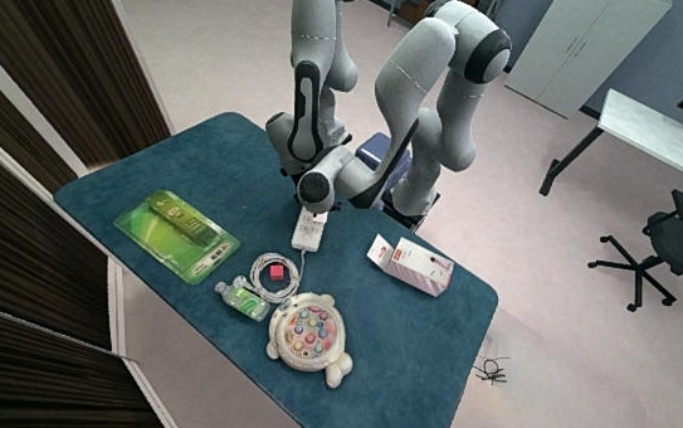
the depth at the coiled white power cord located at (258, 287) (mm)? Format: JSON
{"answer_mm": 901}
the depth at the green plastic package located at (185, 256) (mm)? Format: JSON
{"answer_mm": 924}
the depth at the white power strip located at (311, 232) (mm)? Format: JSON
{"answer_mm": 1028}
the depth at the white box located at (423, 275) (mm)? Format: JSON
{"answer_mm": 903}
